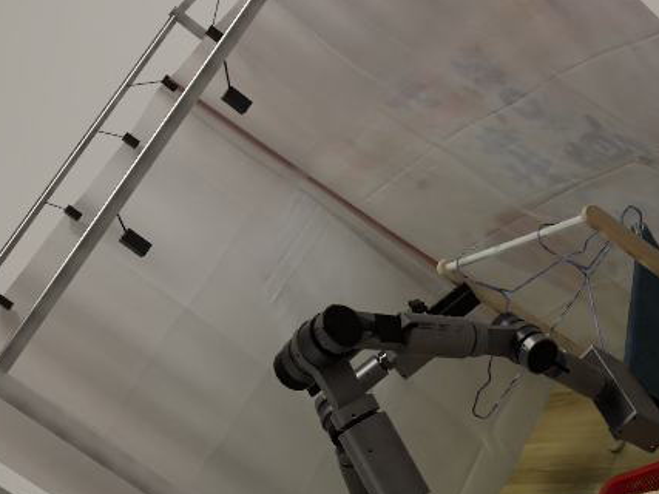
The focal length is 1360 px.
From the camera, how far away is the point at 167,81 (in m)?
2.406

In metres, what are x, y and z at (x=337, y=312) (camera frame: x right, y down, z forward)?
(0.009, 0.079, 1.630)

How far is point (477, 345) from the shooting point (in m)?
1.709

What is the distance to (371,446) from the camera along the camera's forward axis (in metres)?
1.609

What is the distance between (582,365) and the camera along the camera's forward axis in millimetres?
1765

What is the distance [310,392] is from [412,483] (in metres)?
0.187

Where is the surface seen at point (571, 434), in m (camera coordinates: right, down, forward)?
(0.459, 0.355, 2.552)

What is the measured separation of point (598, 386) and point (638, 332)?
29.7cm

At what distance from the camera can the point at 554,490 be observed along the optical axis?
2.472 meters

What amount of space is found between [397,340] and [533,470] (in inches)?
40.68

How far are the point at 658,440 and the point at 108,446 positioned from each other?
0.847m

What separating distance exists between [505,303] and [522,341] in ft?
1.922

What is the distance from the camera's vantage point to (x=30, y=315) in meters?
1.247

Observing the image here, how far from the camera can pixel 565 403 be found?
8.699 feet

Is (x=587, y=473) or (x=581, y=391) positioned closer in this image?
(x=581, y=391)

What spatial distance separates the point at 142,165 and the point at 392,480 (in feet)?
1.719

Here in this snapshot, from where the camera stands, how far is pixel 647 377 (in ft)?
6.610

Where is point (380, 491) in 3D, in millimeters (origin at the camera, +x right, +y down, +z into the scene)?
(60, 290, 1602)

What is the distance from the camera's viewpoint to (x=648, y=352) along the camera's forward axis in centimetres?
204.8
